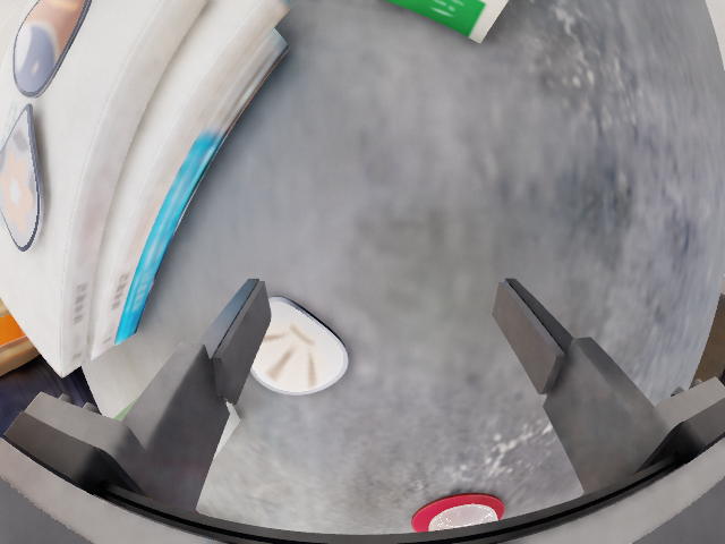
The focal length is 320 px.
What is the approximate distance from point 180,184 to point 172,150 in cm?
3.1

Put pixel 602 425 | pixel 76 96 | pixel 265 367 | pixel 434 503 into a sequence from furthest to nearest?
pixel 434 503
pixel 265 367
pixel 76 96
pixel 602 425

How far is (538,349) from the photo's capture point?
0.075 meters

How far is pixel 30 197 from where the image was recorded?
0.279ft

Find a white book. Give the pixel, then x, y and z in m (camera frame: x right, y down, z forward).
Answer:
(182,105), at (-0.072, -0.067, 0.101)

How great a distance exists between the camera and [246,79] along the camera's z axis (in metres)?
0.129

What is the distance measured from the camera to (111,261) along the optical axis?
0.123 m

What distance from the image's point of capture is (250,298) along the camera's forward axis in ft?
0.301

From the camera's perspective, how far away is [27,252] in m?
0.099

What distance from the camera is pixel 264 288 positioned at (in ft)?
0.335

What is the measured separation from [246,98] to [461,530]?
0.597ft

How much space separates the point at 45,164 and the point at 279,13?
12.5 cm

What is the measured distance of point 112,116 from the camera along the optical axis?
0.085 meters

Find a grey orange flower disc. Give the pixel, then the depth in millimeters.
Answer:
(16, 181), 82 millimeters

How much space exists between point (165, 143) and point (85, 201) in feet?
0.145

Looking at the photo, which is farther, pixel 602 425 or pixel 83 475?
pixel 602 425

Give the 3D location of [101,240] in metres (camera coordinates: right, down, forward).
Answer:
(-0.131, -0.016, 0.121)

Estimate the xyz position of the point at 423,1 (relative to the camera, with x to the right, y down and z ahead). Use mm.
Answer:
(30, -132, 113)

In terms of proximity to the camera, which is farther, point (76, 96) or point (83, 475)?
point (76, 96)
